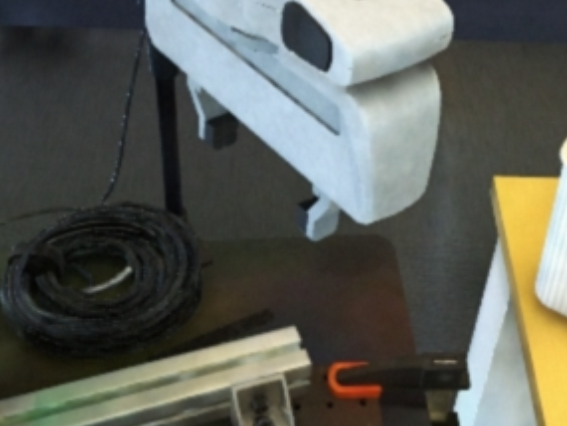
In this image, the spot at pixel [339, 413] is behind the spot at pixel [265, 72] by roughly 252 mm.
The camera sees the spot at pixel [424, 22] at a depth of 401 mm.
The z-distance from the camera to the spot at pixel [203, 397] is 685 mm.
The spot at pixel [359, 293] lies at a distance from the spot at pixel [265, 72] of about 390 mm.
